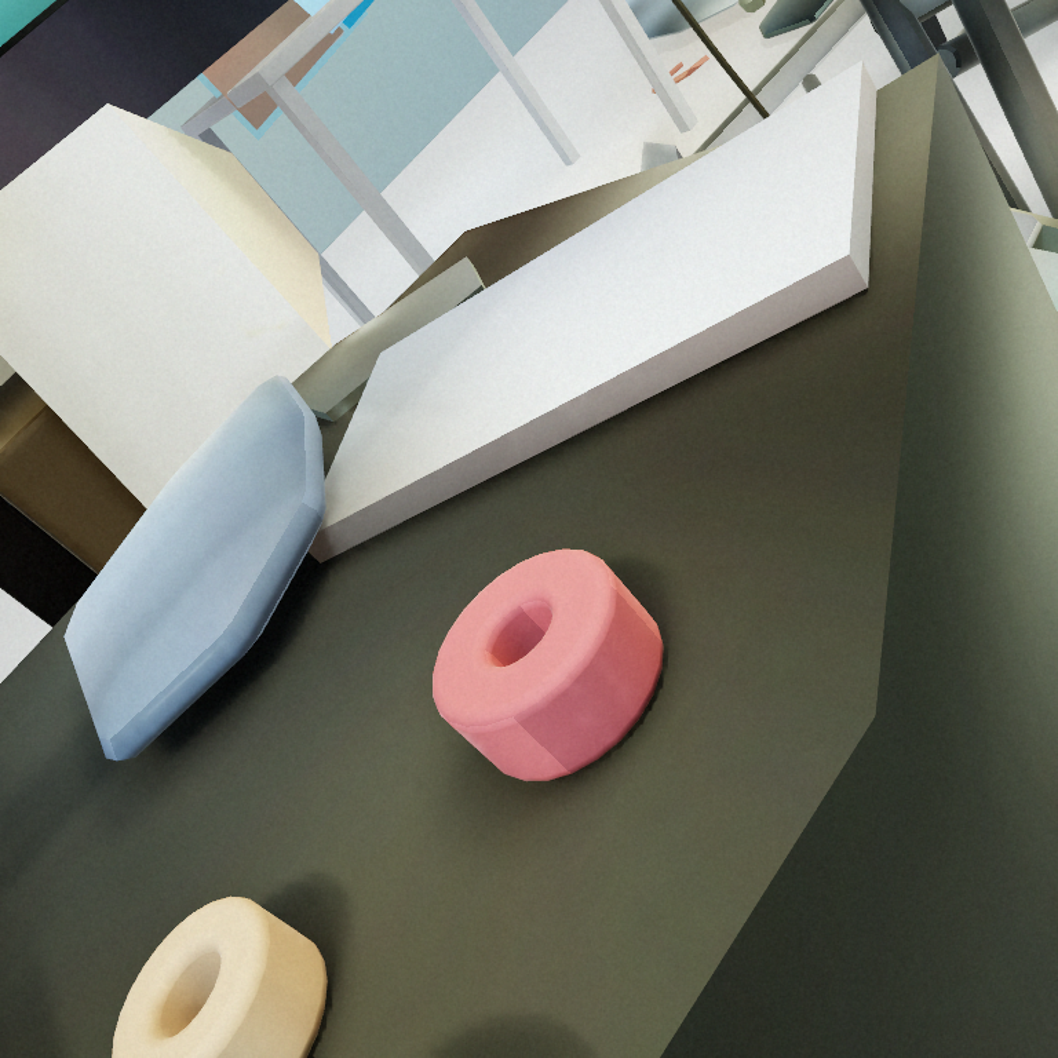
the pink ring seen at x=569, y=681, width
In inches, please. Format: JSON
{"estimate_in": 1.2}
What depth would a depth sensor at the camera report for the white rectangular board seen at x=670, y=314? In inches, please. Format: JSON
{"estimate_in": 8.4}
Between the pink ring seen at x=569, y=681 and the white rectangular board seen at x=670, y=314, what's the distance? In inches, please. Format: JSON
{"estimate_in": 3.9}
